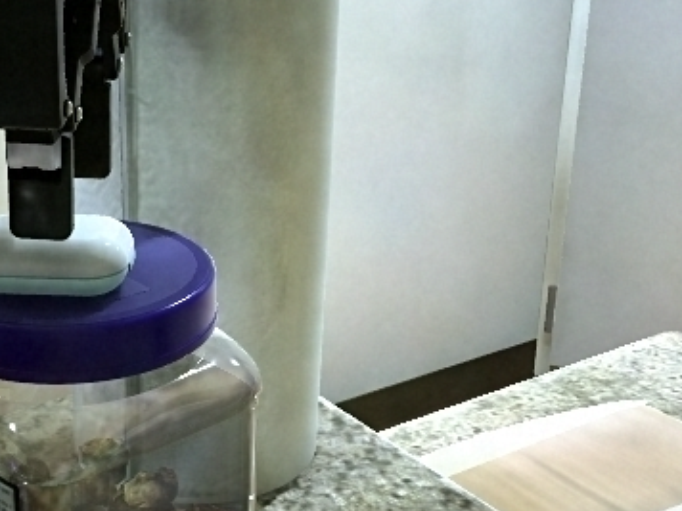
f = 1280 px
**Question:** Which is farther away in this picture, point [355, 117] or the clear container at [154, 481]?
**Answer:** point [355, 117]

**Question:** closer to camera: point [211, 44] or point [16, 175]?
**Answer:** point [16, 175]

**Question:** Which of point [659, 458] and point [336, 198] is at the greater distance from the camera?
**Answer:** point [336, 198]

**Question:** Please verify whether the lens is less than 50 inches from point [318, 249].
**Answer:** yes

**Question:** Give me the range from the camera to point [318, 157]. Give it in inches. No need to be exact. Don't use digits.
**Answer:** twenty-four inches

